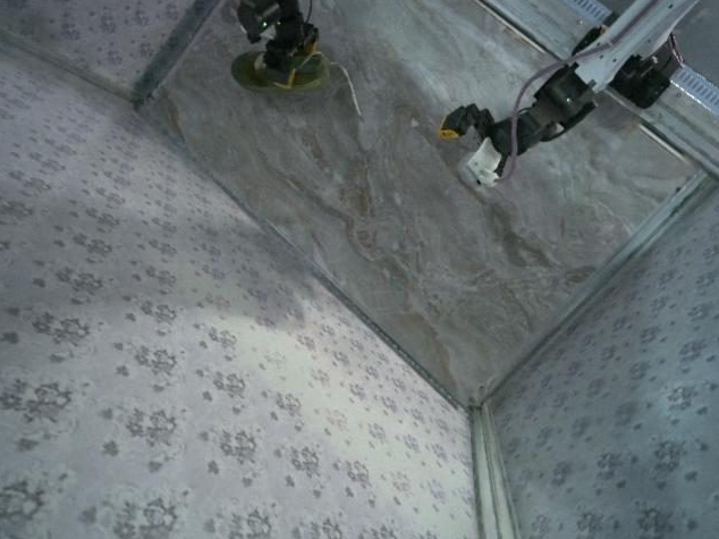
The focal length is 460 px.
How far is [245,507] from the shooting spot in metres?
0.37

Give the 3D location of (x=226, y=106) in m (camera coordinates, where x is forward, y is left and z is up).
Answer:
(1.161, 0.340, 0.417)

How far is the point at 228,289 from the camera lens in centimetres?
70.2

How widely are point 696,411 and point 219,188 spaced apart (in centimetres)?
106.5

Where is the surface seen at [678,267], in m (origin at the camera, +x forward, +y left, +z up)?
(0.810, -0.567, 0.004)

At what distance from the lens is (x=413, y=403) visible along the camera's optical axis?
2.910 ft

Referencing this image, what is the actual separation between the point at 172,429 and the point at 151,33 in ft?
3.68

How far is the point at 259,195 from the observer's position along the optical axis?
3.766ft

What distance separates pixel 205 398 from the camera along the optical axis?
450mm

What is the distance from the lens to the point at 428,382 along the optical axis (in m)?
1.07

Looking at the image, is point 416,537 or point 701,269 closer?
point 416,537

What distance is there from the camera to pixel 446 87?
1048mm

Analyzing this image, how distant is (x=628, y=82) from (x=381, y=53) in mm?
539

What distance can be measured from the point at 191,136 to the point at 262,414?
3.000 feet

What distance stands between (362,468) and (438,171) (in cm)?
70.9

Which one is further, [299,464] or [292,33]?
[292,33]

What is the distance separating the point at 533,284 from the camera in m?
1.02

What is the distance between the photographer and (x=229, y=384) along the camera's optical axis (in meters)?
0.50

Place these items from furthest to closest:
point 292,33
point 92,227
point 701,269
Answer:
point 292,33, point 701,269, point 92,227

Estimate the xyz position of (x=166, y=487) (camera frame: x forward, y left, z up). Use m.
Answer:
(0.334, 0.142, -0.160)

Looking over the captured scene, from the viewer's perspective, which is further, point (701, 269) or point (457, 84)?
point (457, 84)

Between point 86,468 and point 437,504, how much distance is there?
0.46m

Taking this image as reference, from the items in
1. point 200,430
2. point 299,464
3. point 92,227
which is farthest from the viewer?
point 92,227
